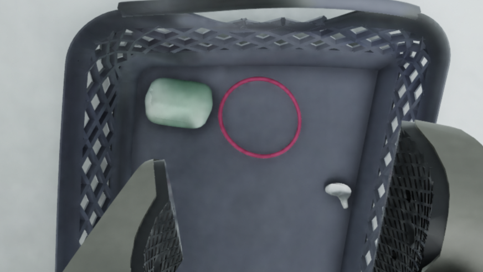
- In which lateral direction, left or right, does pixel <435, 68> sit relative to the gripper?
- right
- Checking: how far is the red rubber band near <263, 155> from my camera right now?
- about 27.8 cm
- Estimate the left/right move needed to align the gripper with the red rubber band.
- left: 0.6 cm
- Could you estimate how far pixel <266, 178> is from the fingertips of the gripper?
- about 15.4 cm
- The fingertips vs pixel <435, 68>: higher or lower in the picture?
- lower
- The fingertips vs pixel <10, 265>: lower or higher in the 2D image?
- higher
